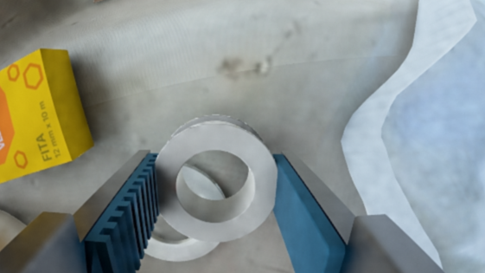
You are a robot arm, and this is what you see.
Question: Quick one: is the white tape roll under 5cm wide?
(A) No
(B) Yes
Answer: B

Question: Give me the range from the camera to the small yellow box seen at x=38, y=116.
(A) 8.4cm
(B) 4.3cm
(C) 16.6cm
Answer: A

